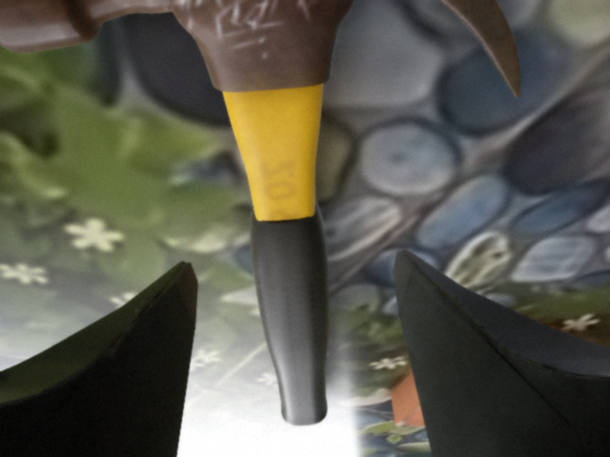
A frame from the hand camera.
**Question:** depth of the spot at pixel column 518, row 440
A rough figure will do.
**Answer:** 3 in

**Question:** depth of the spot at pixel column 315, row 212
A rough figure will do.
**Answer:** 7 in

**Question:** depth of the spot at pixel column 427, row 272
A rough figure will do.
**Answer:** 5 in

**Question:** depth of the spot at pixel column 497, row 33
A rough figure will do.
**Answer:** 5 in

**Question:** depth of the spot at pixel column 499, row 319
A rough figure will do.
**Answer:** 4 in

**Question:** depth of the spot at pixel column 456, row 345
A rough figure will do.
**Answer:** 4 in

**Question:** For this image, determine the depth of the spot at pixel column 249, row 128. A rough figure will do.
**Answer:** 6 in

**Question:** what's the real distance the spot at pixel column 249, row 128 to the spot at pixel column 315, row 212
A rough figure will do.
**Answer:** 2 in

